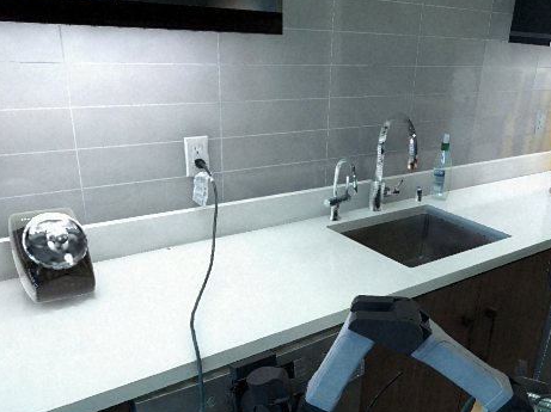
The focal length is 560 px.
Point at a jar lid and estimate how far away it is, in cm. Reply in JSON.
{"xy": [71, 244], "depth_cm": 127.0}
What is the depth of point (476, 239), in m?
2.098
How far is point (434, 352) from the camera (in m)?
0.960
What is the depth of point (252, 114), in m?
1.703
